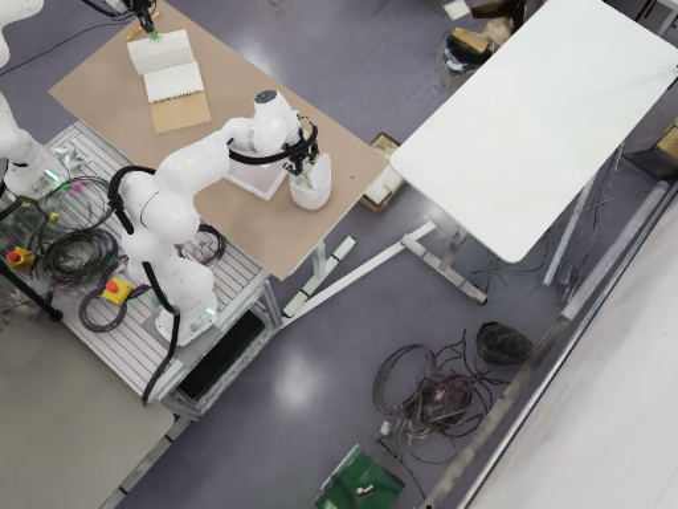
Q: nearer the camera? the green case at (378, 491) or the white trash bin at (319, 174)
A: white trash bin
Q: Give the depth of the white paper at (170, 52) relative to the camera. Answer in meters. Leave out the unit.
A: 2.02
Q: farther from camera: the brown spiral notebook at (174, 104) than the surface at (670, 224)? Answer yes or no.
A: no
Q: Please verify whether the lens is less than 2.1 meters from the surface at (382, 305). Answer yes or no.
A: no
Q: What's the z-distance of the surface at (49, 308) from the camera, in meters? Leave out the unit.
A: 1.91
